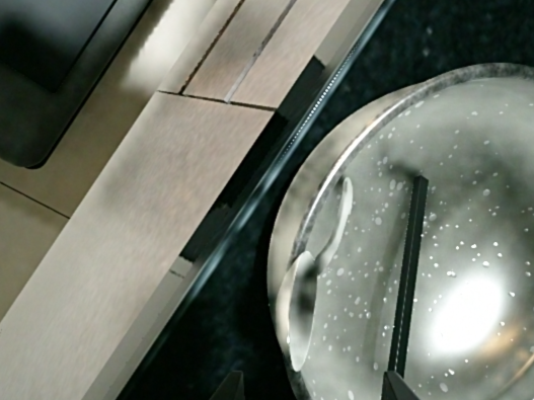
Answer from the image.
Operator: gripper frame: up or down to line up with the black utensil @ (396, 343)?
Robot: down
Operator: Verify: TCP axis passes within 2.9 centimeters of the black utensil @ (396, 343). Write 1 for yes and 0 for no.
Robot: 0
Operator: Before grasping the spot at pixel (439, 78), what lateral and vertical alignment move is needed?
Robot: right 5 centimeters, up 6 centimeters
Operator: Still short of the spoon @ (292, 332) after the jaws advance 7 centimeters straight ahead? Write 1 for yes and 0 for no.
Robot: 0
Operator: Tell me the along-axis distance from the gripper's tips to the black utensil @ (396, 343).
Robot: 8 centimeters
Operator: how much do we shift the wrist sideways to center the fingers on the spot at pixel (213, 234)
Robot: left 5 centimeters
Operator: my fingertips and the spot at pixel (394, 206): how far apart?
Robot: 15 centimeters
